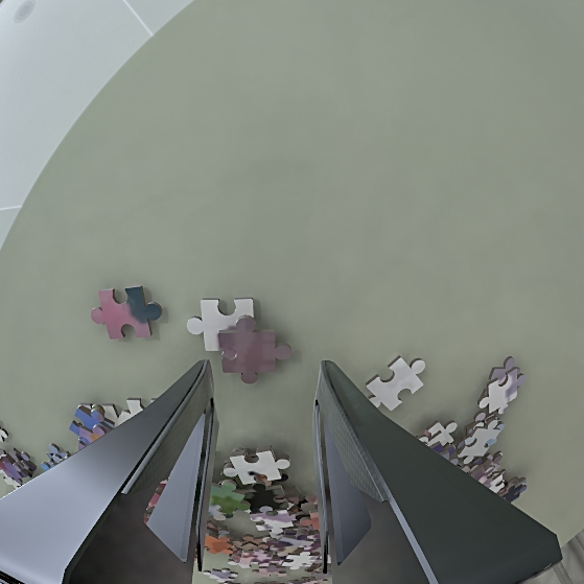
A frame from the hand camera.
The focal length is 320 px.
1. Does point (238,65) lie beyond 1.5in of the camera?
yes
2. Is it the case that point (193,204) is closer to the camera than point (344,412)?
no
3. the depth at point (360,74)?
3.3in
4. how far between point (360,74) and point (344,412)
3.9in
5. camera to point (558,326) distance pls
4.7in
